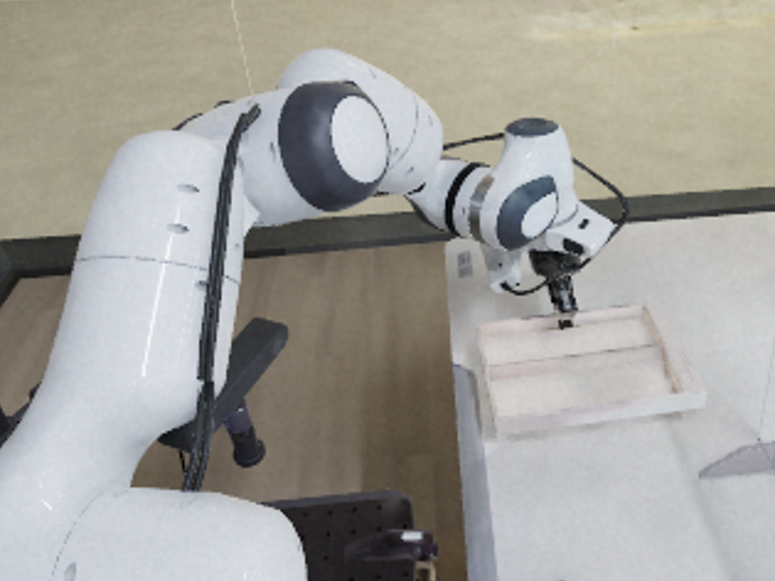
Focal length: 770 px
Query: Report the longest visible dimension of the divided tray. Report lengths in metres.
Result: around 0.294 m
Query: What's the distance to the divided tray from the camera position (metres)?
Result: around 1.085 m
